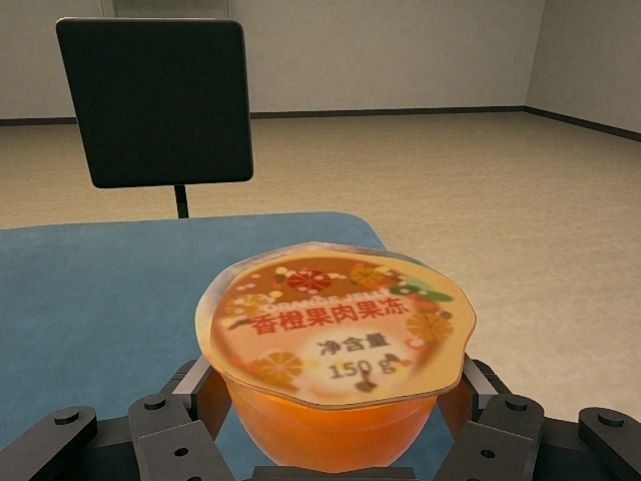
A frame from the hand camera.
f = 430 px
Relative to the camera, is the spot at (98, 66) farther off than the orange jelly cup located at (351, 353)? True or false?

true

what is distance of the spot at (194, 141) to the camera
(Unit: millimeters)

roughly 1134mm

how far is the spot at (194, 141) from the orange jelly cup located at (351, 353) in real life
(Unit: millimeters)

roughly 1112mm

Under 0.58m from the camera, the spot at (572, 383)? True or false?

false

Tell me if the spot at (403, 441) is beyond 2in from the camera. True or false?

true

